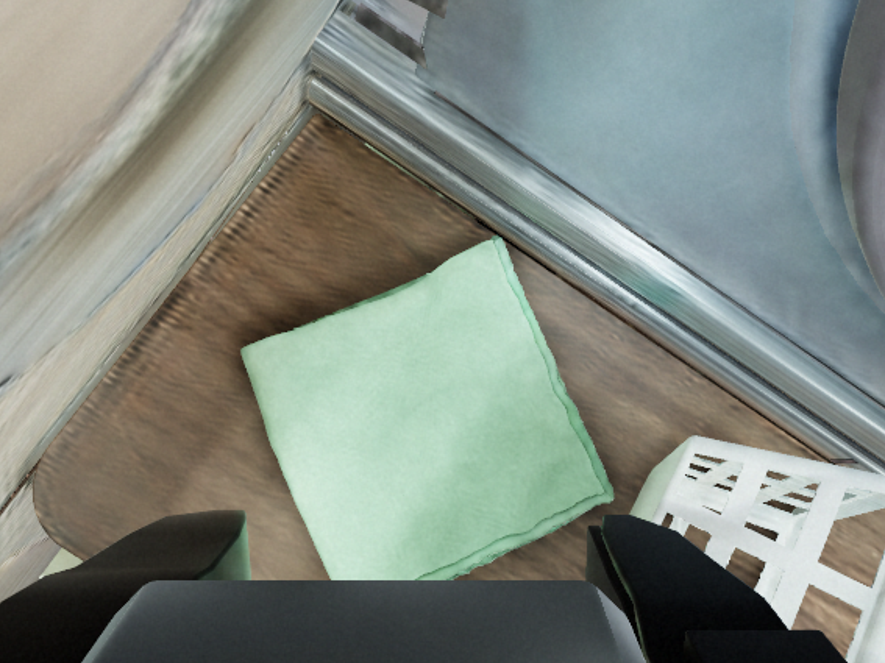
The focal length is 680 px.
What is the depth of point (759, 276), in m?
0.211
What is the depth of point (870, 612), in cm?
16.5
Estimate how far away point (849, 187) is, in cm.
13.8
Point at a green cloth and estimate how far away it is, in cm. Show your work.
Location: (389, 467)
Edges: (290, 489), (558, 369)
Size in pixels = √((558 - 290)² + (489 - 369)²) = 294 px
Physical size ≈ 10.2 cm
Depth = focal length × physical size / size in pixels = 680 × 10.2 / 294 = 23.6 cm
